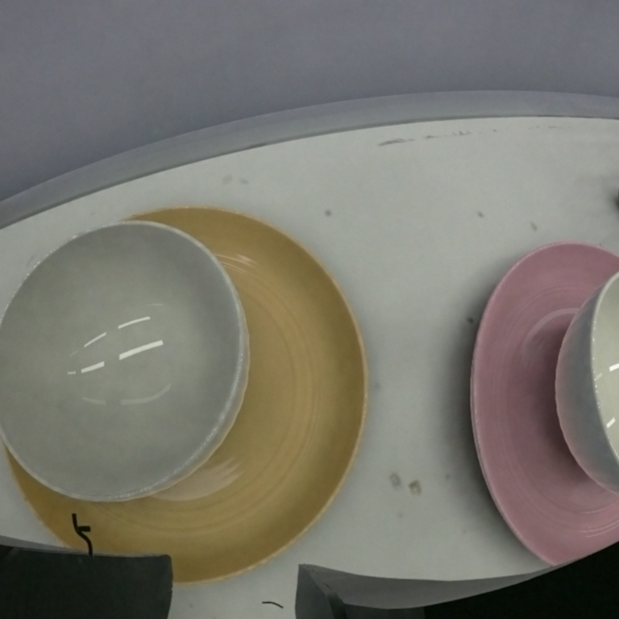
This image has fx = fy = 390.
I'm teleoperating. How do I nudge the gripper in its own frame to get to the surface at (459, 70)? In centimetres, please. right: 17.7 cm; up: 24.0 cm; forward: 24.5 cm
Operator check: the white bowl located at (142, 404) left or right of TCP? left
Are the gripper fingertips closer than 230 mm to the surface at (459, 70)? no
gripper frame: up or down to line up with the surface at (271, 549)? down
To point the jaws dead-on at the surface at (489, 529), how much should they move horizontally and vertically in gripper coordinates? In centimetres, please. right: 12.1 cm; down: 7.5 cm
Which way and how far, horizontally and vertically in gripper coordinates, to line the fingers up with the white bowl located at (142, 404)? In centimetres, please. left: 5.8 cm; down: 1.1 cm
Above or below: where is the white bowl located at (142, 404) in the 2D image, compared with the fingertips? above
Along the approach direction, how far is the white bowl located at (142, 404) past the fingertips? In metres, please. around 0.112 m
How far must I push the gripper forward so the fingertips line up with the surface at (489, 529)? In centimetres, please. around 7.9 cm
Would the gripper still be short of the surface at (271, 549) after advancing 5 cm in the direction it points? yes
